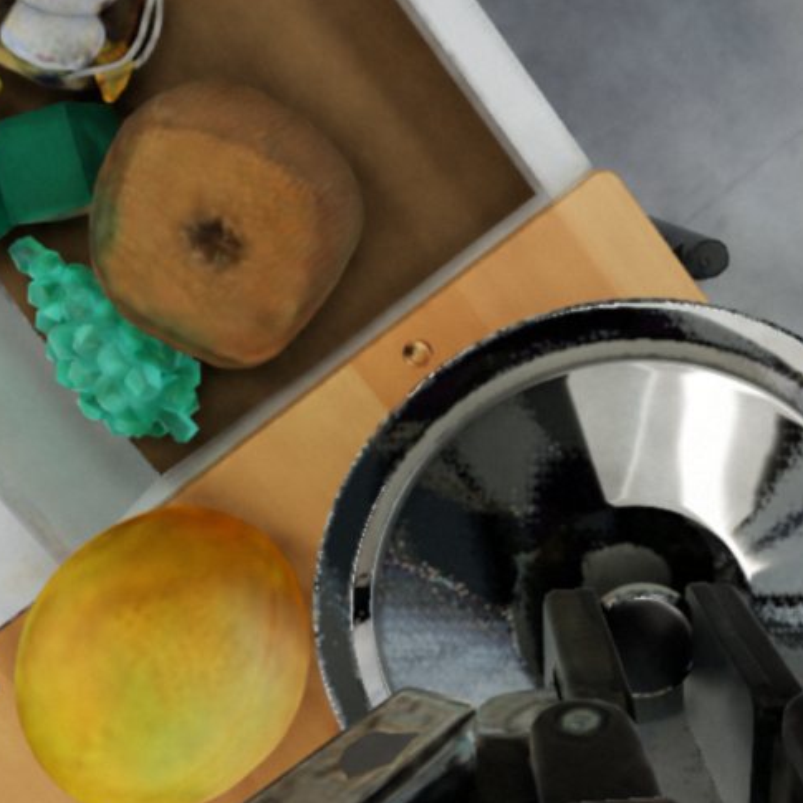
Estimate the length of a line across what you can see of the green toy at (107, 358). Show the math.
Actual span ≈ 6.6 cm
Endpoints: (28, 290), (194, 433)
Apparent span = √((194 − 28)² + (433 − 290)²) = 219 px
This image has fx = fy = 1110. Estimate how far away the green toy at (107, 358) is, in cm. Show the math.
Distance from the camera = focal length × actual span ÷ apparent span = 1110 × 6.6 ÷ 219 = 33.5 cm
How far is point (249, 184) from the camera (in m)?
0.287
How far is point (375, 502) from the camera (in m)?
0.169
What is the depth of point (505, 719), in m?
0.135
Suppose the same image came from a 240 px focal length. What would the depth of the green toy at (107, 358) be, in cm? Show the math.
Distance from the camera = focal length × actual span ÷ apparent span = 240 × 6.6 ÷ 219 = 7.2 cm
